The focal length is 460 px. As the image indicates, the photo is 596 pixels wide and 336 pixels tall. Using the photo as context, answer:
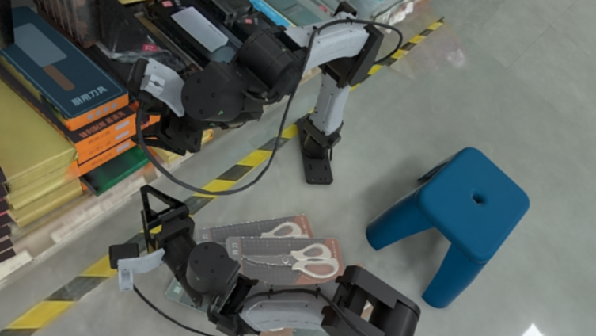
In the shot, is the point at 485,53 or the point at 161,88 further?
the point at 485,53

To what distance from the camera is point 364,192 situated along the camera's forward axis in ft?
3.860

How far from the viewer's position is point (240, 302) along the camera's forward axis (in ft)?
2.325

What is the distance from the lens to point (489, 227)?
0.962 meters

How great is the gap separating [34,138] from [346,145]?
0.743 meters

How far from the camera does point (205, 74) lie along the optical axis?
1.880 ft

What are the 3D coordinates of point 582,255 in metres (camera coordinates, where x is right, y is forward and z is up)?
(0.823, 1.267, -0.252)

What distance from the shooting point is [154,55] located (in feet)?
2.856

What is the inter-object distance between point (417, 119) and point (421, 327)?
2.107 ft

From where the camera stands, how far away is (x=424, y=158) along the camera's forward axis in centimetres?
130.7

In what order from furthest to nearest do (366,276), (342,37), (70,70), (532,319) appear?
(532,319)
(70,70)
(342,37)
(366,276)

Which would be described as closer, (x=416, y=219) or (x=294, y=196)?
(x=416, y=219)

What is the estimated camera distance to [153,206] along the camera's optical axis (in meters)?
1.001

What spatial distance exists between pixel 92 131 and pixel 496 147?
116.6 cm

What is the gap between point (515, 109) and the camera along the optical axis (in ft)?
5.118

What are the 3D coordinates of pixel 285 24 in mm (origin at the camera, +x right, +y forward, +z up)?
(-31, 1207, 369)

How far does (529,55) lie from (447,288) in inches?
47.62
